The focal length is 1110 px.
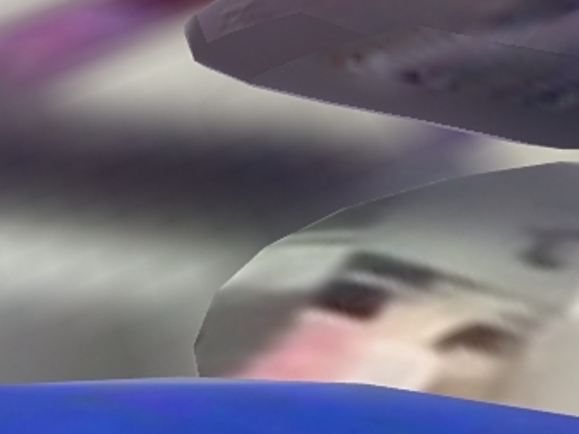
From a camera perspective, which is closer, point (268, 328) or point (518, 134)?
point (268, 328)

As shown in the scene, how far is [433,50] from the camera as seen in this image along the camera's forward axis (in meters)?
0.219

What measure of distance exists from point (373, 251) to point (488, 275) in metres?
0.023

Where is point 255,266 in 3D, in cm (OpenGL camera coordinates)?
(-0.7, -1.0, -21.8)

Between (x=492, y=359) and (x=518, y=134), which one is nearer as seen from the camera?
(x=492, y=359)

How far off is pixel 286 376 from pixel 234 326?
0.056 ft

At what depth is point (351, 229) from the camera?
219 millimetres

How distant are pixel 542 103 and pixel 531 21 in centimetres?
1.6

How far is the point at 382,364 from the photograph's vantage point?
19.1 cm

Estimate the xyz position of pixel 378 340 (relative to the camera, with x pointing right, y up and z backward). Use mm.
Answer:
(15, -21, -195)

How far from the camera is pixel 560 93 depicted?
8.46 inches

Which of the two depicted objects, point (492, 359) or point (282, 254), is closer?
point (492, 359)

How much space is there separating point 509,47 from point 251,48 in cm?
5.5

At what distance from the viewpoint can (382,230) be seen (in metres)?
0.216

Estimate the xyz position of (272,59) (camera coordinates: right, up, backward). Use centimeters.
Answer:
(-0.4, 3.4, -23.4)

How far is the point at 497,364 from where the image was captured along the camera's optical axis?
0.186 m

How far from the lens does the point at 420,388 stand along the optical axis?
186 mm

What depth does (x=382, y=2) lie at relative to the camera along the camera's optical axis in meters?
0.223

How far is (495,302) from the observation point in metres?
0.196

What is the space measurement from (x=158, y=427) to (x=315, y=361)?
0.254ft
